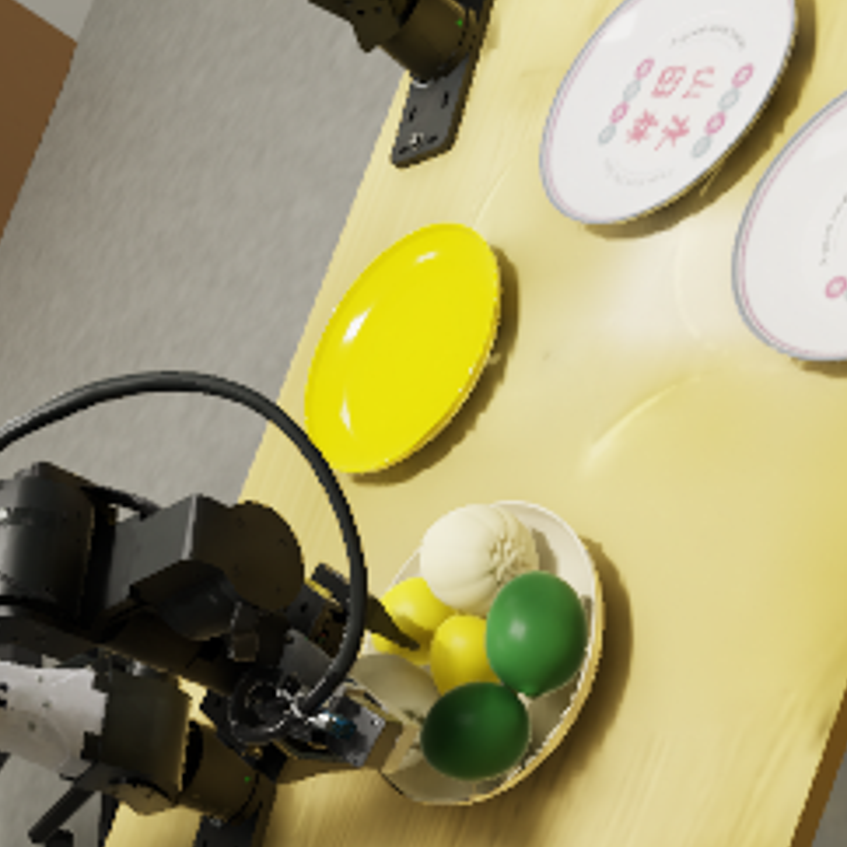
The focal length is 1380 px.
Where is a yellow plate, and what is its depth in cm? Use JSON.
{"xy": [400, 365], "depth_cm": 104.1}
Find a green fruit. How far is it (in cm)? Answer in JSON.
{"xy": [491, 729], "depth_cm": 77.2}
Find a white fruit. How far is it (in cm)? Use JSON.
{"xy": [456, 551], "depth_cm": 81.3}
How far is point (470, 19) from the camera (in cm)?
110.1
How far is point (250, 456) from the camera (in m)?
2.626
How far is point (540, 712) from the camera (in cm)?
81.4
